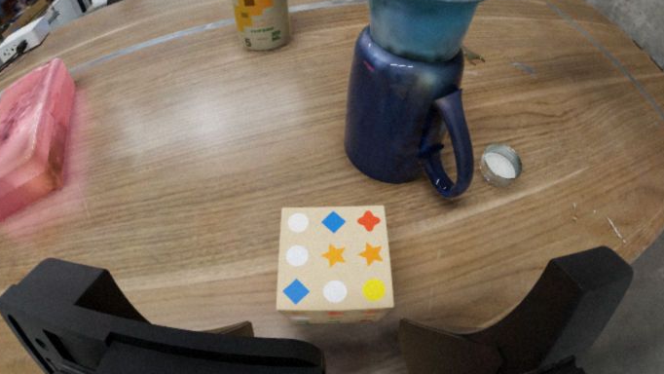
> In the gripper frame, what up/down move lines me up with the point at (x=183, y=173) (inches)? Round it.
In gripper coordinates, the vertical correction needed to align with the point at (x=183, y=173) is 1in up.
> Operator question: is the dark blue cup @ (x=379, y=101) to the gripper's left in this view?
No.
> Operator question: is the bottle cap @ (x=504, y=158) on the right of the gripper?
Yes.
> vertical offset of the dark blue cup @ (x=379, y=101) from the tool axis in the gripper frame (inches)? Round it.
The TCP, moving up or down in the end effector's frame to center on the dark blue cup @ (x=379, y=101), needs to go 4in up.
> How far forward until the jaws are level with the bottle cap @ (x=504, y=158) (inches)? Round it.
Close to 5in.
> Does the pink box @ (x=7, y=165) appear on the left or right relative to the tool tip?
It's left for the pink box @ (x=7, y=165).
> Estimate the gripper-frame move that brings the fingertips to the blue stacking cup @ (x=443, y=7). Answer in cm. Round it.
Move 6cm to the right, 15cm up and 4cm forward.
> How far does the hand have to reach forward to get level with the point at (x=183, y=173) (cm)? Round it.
13cm forward.
